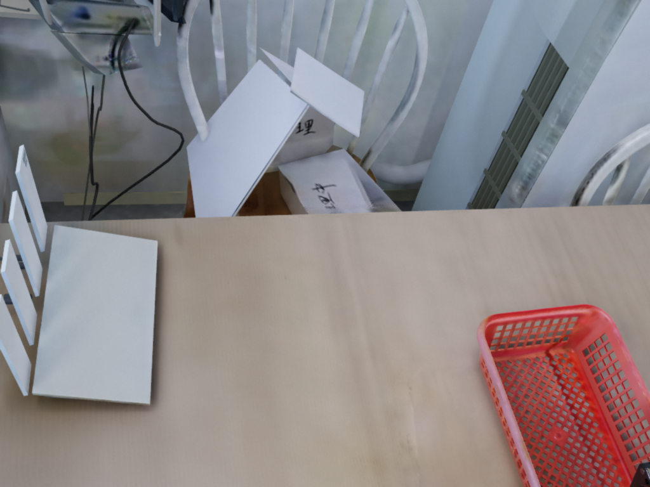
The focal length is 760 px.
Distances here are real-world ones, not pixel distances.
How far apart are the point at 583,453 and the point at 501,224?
35.1 centimetres

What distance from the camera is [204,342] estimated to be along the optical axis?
929 millimetres

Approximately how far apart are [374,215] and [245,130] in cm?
32.3

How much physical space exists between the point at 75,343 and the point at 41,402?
2.98 inches

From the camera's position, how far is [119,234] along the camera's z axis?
3.294 feet

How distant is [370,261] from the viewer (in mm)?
1040

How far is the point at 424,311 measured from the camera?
39.54 inches

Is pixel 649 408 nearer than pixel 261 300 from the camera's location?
Yes

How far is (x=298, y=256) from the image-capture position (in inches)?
40.41

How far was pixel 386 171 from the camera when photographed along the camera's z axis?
1.961 meters

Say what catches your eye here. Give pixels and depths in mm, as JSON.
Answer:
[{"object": "white chair", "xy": [422, 62], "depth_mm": 1332}, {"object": "red plastic basket", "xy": [586, 335], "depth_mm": 977}, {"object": "white router", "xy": [100, 295], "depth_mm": 907}, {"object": "white board", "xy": [228, 144], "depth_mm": 1330}]

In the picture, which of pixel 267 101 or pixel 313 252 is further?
pixel 267 101

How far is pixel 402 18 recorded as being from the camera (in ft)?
4.239

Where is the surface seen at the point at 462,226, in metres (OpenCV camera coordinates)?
(0.200, -0.025, 1.103)

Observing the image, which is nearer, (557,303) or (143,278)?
(143,278)

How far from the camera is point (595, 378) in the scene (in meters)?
0.982

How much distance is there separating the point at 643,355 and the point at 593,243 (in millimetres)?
185

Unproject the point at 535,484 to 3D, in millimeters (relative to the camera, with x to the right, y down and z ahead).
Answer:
(223, 256, 803)
